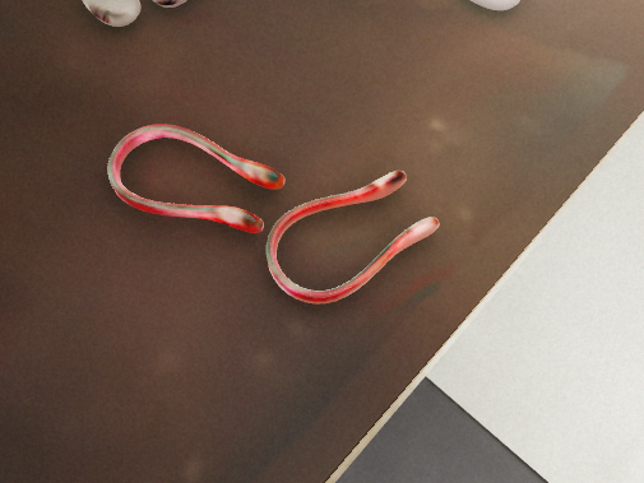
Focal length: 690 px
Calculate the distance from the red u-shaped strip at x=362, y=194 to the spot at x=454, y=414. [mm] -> They're about 422 millimeters apart.
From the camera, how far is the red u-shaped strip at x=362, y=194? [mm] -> About 152 millimeters from the camera.
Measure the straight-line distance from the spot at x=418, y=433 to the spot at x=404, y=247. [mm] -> Straight line: 410 millimeters.
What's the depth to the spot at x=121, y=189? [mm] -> Its depth is about 152 millimeters.
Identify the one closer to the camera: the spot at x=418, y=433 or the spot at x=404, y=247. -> I'd say the spot at x=404, y=247.
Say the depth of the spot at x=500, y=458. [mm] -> Its depth is about 523 millimeters.
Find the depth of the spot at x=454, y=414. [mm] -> I'd estimate 536 millimeters.
